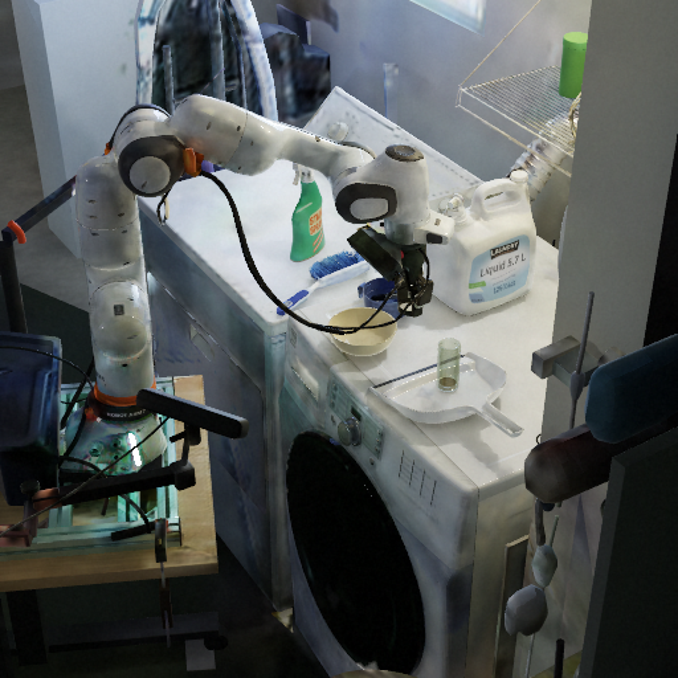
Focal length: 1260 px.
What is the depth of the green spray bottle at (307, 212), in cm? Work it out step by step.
Physical span ≈ 19.5 cm
Edges: (307, 182), (307, 259)
Apparent span = 259 - 182 = 77 px
Distance from the camera = focal length × physical span / apparent span = 1260 × 19.5 / 77 = 319.1 cm
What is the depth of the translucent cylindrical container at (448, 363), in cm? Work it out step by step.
Physical span ≈ 10.7 cm
Edges: (447, 391), (449, 337)
Apparent span = √((449 - 447)² + (391 - 337)²) = 54 px
Distance from the camera = focal length × physical span / apparent span = 1260 × 10.7 / 54 = 249.7 cm
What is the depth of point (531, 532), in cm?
218.4
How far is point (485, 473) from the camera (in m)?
2.28
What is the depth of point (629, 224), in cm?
170.5
